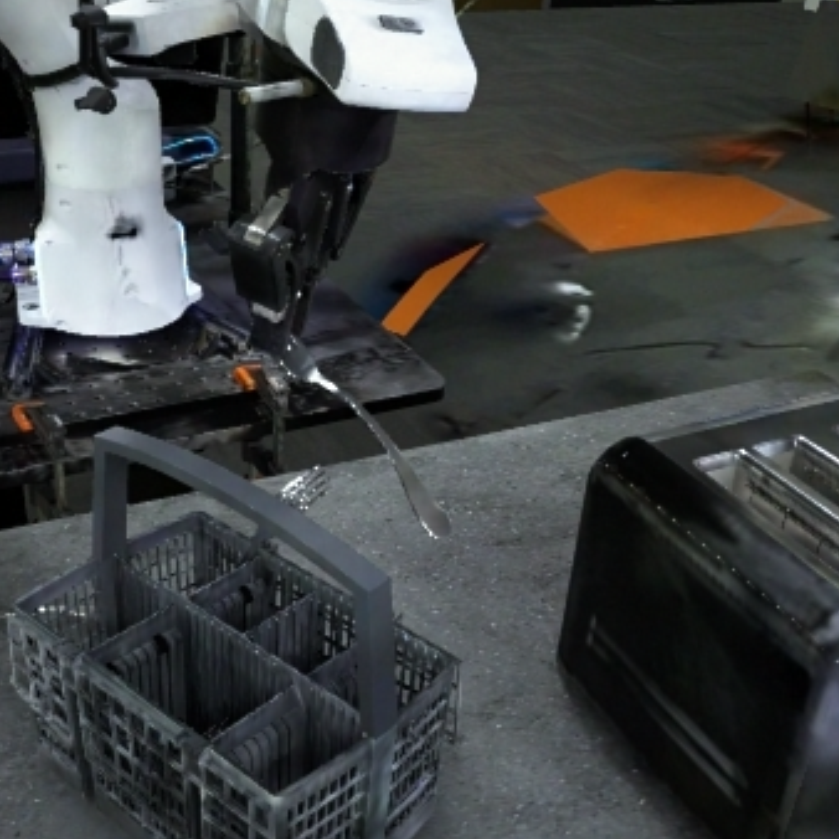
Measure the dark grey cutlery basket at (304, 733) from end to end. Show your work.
True size ≈ 25.5 cm
Edge pixels: (87, 560), (412, 836)
Size in pixels = sqrt((412 - 87)^2 + (836 - 560)^2) = 426 px
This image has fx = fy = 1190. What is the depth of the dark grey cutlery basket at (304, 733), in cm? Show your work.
Depth = focal length * true size / size in pixels = 1190 * 25.5 / 426 = 71.2 cm
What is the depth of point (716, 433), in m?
0.764
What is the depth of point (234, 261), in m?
0.612
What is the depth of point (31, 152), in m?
1.607
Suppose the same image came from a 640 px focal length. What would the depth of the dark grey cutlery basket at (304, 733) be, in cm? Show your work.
Depth = focal length * true size / size in pixels = 640 * 25.5 / 426 = 38.3 cm
